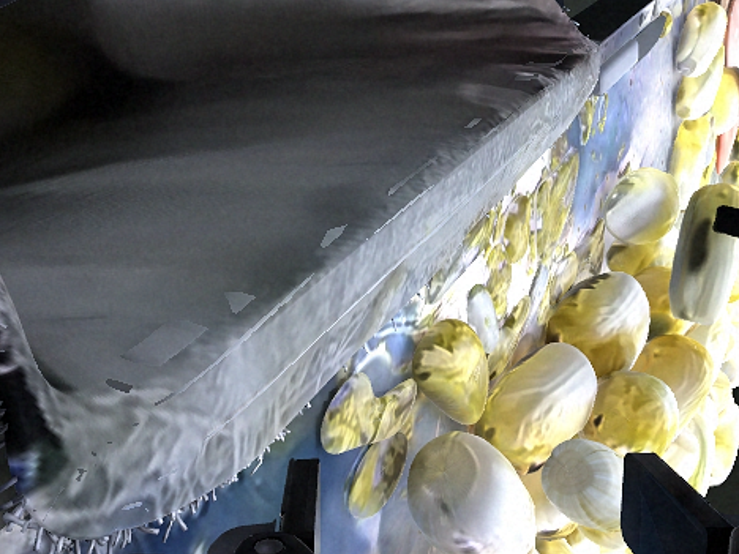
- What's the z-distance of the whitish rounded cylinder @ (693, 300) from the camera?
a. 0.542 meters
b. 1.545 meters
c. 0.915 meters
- a
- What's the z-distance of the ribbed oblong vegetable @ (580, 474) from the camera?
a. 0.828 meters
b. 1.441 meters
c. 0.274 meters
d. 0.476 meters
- d
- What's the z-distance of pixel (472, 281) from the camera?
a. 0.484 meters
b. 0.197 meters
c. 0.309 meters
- a
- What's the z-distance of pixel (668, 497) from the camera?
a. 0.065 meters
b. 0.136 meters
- b
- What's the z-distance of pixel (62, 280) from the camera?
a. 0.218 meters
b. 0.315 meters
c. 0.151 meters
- b
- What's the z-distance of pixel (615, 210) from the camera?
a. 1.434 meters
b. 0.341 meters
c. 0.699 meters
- c
